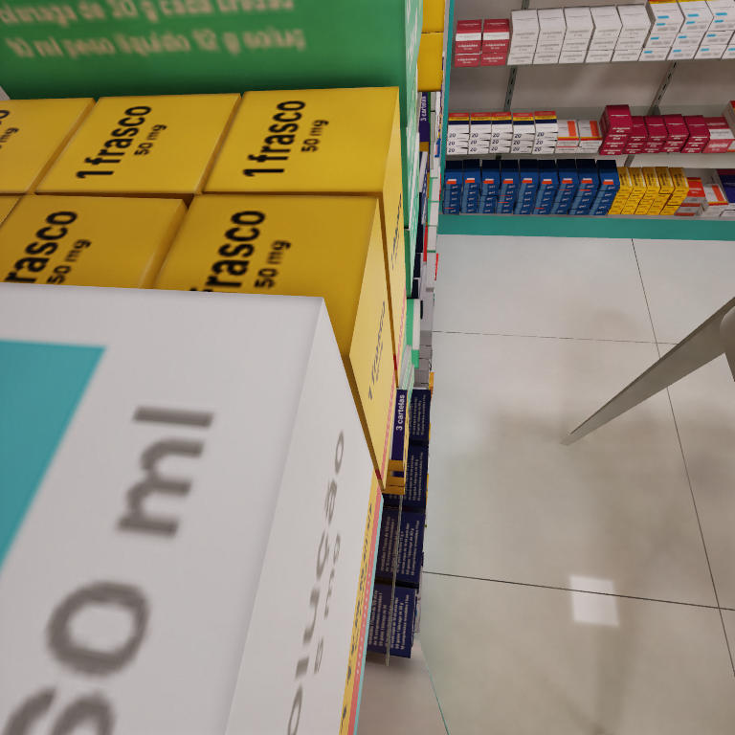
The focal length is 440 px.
How far away from the viewer does the surface at column 509, row 212 sit (m)?
Answer: 1.599
Out of the surface at column 237, row 488 and the surface at column 320, row 734, which is closer in?
Answer: surface at column 237, row 488
How far is the surface at column 320, row 734 located from the surface at column 134, row 112 (m)?
Answer: 0.136
The surface at column 134, row 112 further away than the surface at column 560, row 252?
Answer: nope
